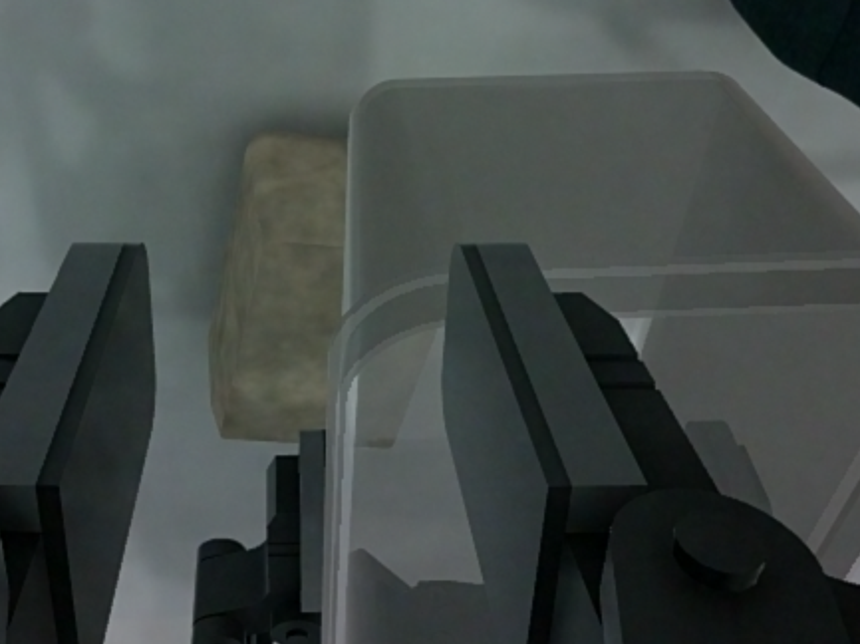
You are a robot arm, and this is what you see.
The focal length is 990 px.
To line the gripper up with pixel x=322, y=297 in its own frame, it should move 0.8 centimetres right and 9.5 centimetres down.
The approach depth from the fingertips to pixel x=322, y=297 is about 16.6 centimetres.
